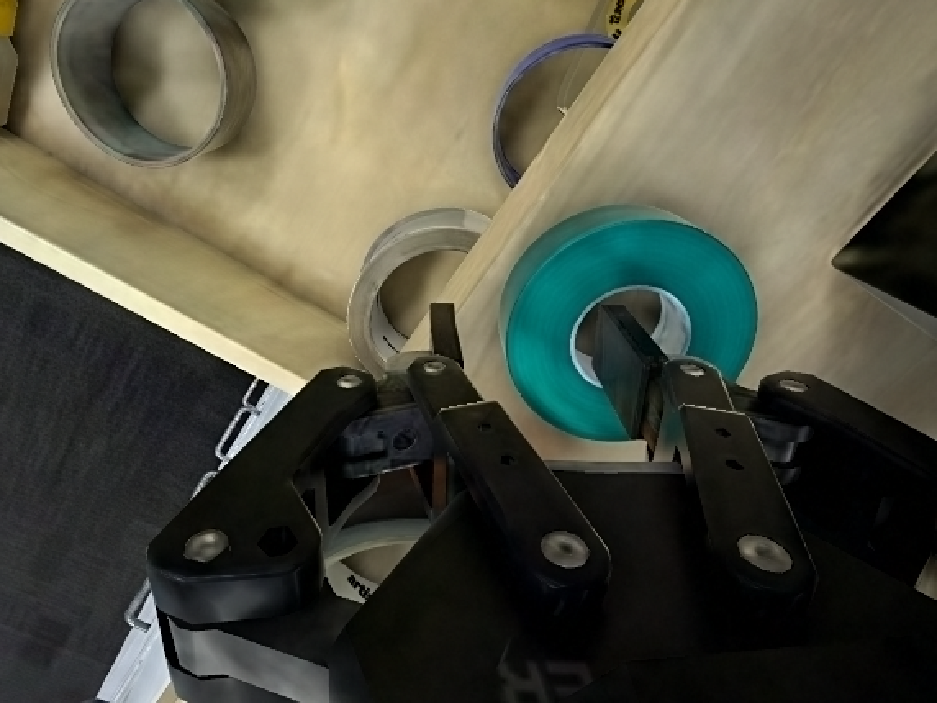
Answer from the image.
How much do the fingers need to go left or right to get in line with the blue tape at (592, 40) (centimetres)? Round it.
About 5 centimetres to the right, I think.
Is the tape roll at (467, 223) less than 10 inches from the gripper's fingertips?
Yes.
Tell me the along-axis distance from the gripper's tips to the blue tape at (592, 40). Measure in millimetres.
Roughly 132 millimetres.
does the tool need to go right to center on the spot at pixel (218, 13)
No.
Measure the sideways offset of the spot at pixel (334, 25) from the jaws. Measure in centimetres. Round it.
Around 8 centimetres to the left.
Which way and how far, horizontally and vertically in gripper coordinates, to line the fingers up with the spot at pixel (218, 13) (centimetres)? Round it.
Move 13 centimetres to the left and 10 centimetres up.
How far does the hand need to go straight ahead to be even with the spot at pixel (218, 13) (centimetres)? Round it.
The spot at pixel (218, 13): 15 centimetres.
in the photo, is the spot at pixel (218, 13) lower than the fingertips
No.
